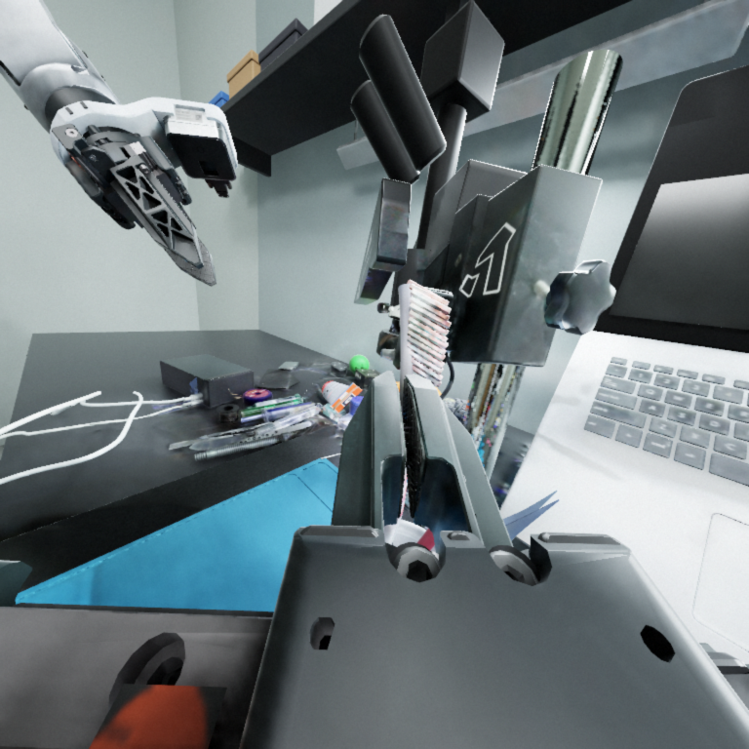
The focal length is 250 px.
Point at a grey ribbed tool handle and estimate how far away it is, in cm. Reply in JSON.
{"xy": [277, 438], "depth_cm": 34.7}
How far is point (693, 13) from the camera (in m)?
0.245
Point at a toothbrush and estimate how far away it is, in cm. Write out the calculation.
Position in the image: (420, 308)
Edge pixels: (400, 348), (445, 348)
Size in pixels = 445 - 400 = 45 px
Physical size ~ 1.6 cm
Depth = focal length * physical size / size in pixels = 250 * 1.6 / 45 = 8.9 cm
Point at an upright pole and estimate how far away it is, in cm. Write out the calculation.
Position in the image: (563, 118)
Edge pixels: (548, 103), (604, 121)
Size in pixels = sqrt((604 - 548)**2 + (121 - 103)**2) = 59 px
Physical size ~ 3.4 cm
Depth = focal length * physical size / size in pixels = 250 * 3.4 / 59 = 14.4 cm
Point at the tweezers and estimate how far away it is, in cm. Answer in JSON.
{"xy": [511, 524], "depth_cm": 10.7}
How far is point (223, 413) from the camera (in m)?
0.379
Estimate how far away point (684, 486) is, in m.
0.202
